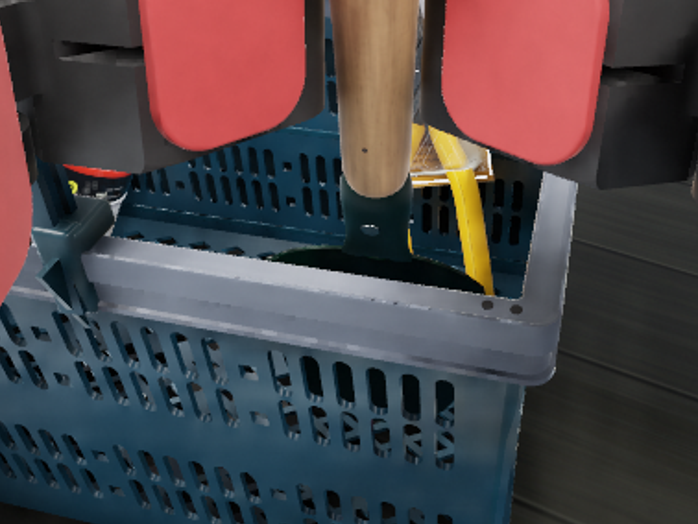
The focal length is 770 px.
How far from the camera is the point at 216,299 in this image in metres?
0.19

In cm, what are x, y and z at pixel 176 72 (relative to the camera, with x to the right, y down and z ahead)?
(-2.6, -2.8, 11.6)

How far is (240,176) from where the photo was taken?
0.41 m

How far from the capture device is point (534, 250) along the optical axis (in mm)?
185

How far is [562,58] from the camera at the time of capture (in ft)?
0.36

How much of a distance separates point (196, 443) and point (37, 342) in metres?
0.06

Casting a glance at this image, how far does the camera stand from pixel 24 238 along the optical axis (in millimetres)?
97

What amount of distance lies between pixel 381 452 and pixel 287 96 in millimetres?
129

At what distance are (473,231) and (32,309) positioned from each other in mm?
184

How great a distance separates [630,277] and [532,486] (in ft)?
0.44

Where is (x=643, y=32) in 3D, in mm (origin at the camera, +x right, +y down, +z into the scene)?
(43, -33, 106)

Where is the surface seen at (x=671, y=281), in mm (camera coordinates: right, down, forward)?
(168, 10, 392)

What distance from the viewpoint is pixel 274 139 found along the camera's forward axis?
1.278 ft

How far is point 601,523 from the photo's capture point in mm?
302

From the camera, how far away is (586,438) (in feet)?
1.08

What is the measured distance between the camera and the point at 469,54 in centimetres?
12.5

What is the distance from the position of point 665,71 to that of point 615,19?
0.047ft
